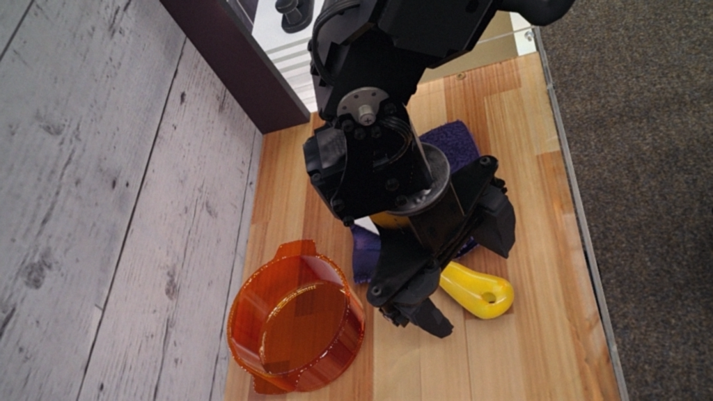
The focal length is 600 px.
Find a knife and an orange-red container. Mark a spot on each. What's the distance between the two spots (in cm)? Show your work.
Knife: pixel (474, 282), depth ≈ 36.0 cm
Orange-red container: pixel (271, 319), depth ≈ 41.9 cm
Offset in the image plane ≈ 13.6 cm
Depth offset = 41.9 - 36.0 = 5.9 cm
Straight-line distance = sqrt(offset in the image plane^2 + depth offset^2) = sqrt(13.6^2 + 5.9^2) = 14.8 cm
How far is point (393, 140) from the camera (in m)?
0.22
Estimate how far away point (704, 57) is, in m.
1.05
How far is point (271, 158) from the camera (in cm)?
51.9
